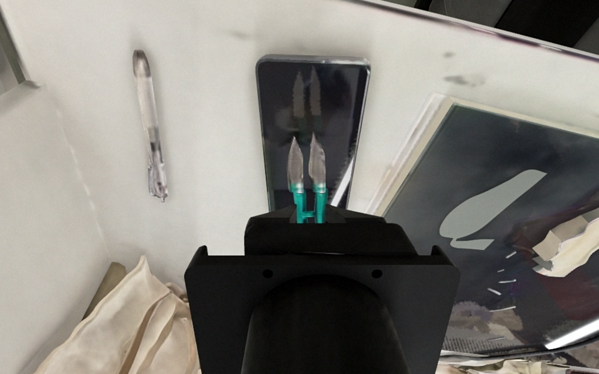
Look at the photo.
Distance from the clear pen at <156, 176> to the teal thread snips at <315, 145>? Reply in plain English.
It comes to 162 mm.
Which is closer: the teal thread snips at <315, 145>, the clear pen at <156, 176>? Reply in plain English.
The teal thread snips, by the look of it.
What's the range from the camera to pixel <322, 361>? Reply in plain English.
The depth is 80 mm.
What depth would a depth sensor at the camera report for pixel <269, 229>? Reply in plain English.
Close to 131 mm.
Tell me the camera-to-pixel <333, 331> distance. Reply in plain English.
Maybe 88 mm.
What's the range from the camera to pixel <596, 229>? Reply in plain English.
It's about 280 mm away.
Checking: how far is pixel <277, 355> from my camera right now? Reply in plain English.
I'd estimate 86 mm.
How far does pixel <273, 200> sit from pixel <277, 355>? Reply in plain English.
roughly 195 mm
